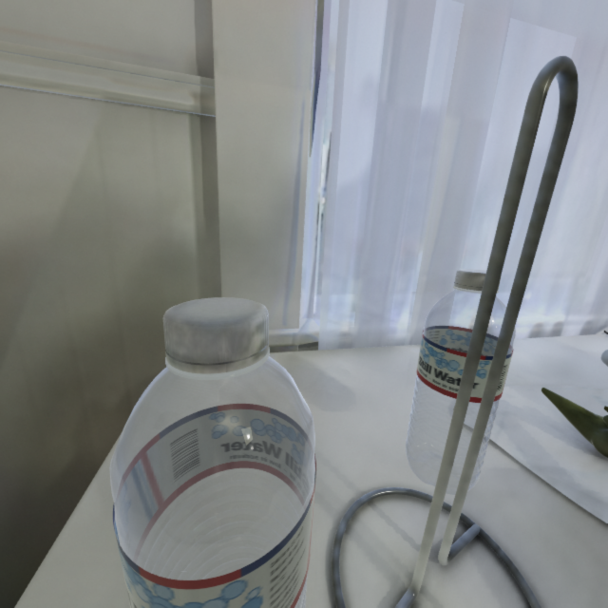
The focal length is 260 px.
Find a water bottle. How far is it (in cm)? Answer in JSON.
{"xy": [205, 524], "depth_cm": 5.8}
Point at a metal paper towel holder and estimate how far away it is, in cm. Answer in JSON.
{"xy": [500, 242], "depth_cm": 10.1}
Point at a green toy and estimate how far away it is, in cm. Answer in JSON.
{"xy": [596, 425], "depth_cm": 27.3}
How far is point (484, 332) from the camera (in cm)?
11.0
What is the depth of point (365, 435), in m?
0.29
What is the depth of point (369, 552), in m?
0.18
